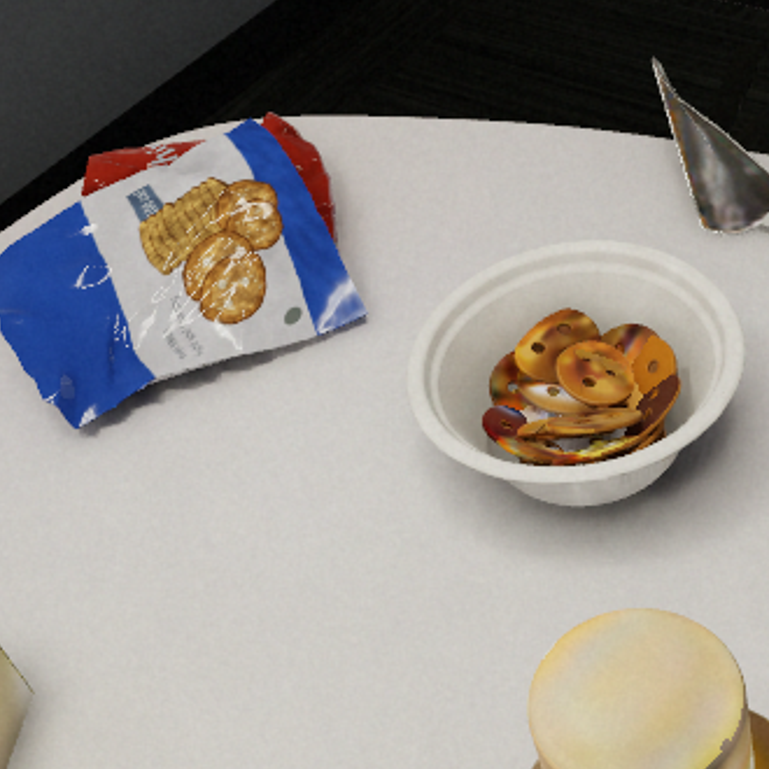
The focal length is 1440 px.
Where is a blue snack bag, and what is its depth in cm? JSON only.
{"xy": [168, 241], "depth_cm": 76.4}
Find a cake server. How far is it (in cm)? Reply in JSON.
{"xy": [751, 189], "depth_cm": 75.8}
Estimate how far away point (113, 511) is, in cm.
69.7
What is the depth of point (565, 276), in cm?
67.1
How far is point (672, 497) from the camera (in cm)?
63.4
